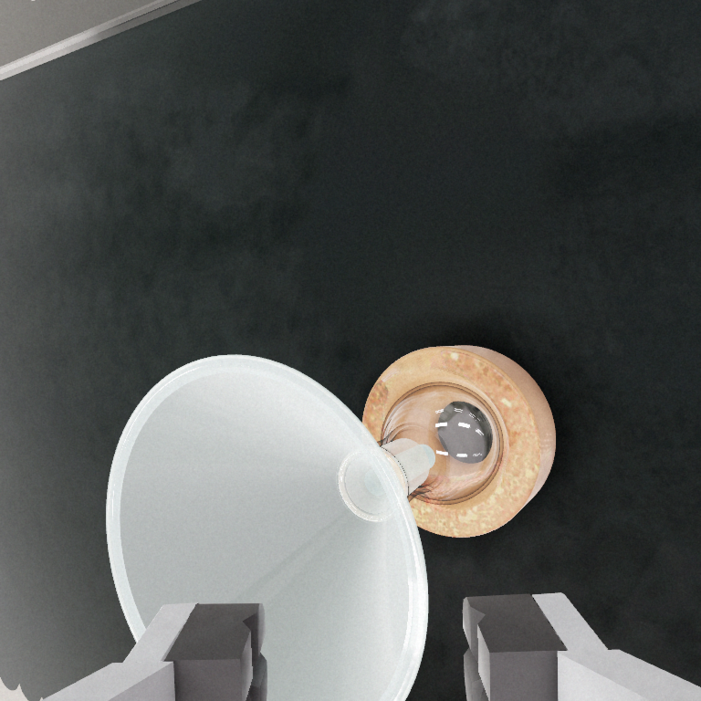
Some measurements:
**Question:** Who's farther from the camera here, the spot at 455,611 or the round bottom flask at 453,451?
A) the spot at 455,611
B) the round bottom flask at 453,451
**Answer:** A)

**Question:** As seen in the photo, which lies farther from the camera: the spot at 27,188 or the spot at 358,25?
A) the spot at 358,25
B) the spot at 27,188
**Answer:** B)

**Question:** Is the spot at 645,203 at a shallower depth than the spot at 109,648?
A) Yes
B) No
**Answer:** A)

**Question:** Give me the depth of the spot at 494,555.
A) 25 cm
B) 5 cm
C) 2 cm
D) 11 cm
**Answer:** A)

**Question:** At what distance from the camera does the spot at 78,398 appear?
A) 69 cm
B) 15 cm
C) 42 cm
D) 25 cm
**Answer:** C)

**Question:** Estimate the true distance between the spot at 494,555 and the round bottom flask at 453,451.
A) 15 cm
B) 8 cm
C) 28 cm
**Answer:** B)

